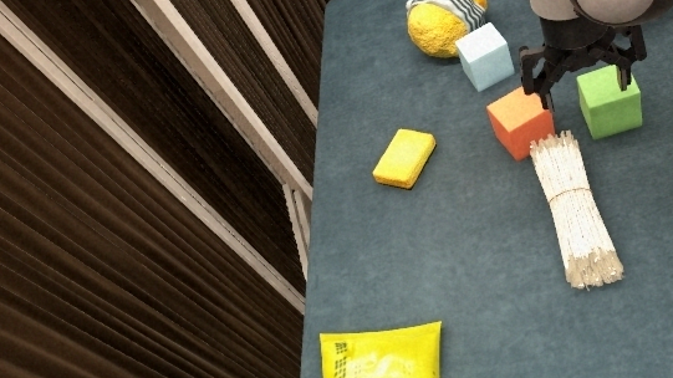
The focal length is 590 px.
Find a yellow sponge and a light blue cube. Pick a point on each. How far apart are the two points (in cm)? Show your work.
Yellow sponge: pixel (394, 164), depth ≈ 95.4 cm
Light blue cube: pixel (487, 46), depth ≈ 97.2 cm
Offset across the image ≈ 25.0 cm
Depth offset = 97.2 - 95.4 = 1.8 cm
Total distance = √(offset across the image² + depth offset²) = √(25.0² + 1.8²) = 25.1 cm
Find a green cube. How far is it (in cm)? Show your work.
Position in the image: (607, 105)
Edges: (601, 68), (620, 132)
Span in the image = √((620 - 601)² + (132 - 68)²) = 67 px
Physical span ≈ 9.7 cm
Depth = focal length · physical span / span in the image = 590 · 9.7 / 67 = 85.4 cm
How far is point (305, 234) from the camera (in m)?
1.918
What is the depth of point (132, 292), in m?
1.023
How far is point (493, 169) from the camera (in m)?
0.916
